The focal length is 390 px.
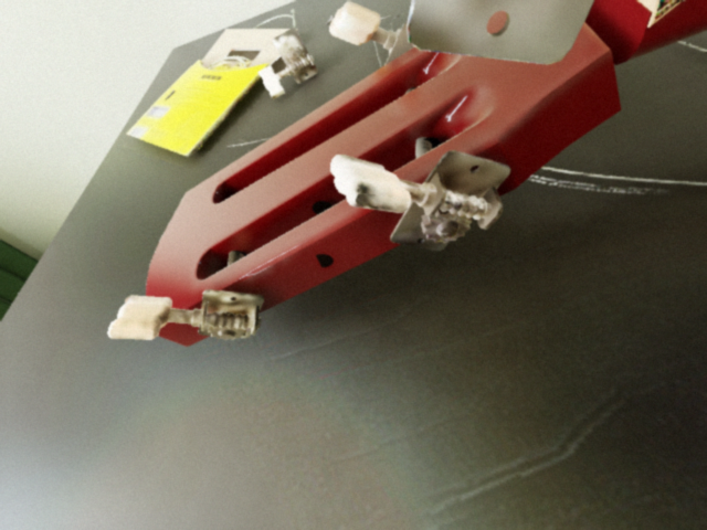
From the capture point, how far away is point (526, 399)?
0.132 meters

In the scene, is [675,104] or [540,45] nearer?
[540,45]

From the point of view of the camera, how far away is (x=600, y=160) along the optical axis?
0.175 meters

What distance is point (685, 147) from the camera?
0.538 ft

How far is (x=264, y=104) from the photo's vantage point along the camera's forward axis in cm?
31.3

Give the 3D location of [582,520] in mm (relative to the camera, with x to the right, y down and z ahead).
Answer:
(65, 72, 110)

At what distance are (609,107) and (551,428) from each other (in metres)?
0.096

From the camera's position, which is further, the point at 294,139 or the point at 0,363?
the point at 0,363

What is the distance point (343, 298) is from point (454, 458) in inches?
3.18

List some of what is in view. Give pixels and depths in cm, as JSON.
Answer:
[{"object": "tuning peg", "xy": [431, 221], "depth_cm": 10.2}, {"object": "yellow string packet", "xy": [180, 114], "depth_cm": 32.9}]

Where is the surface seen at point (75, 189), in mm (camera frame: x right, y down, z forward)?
(-497, -135, 699)

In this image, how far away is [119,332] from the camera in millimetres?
111

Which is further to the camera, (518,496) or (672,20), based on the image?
(518,496)

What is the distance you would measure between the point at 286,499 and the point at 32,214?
2.933ft

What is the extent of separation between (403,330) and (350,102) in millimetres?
91

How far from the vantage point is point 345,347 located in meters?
0.167

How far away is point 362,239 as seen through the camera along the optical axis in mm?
117

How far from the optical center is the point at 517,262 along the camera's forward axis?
16.1 centimetres
